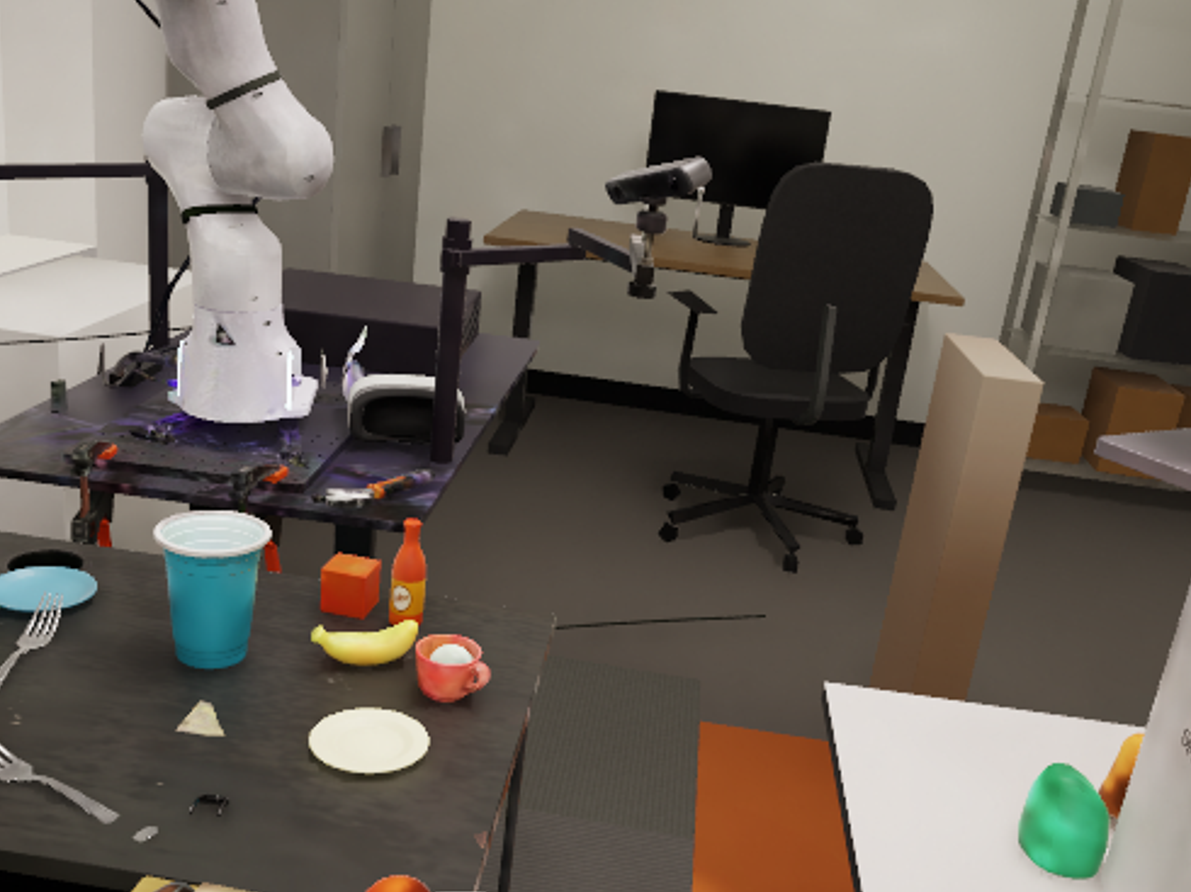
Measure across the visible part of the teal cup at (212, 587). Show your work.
Actual size ≈ 14.5 cm
Edge pixels: (212, 510), (212, 668)
Size in the image = 668 - 510 = 158 px
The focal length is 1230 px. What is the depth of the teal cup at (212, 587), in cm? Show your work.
Depth = focal length · actual size / size in the image = 1230 · 14.5 / 158 = 112.9 cm
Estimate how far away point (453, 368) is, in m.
1.610
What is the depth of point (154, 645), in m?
1.131
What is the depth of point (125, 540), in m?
2.549
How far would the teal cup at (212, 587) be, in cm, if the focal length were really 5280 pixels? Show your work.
Depth = focal length · actual size / size in the image = 5280 · 14.5 / 158 = 484.6 cm
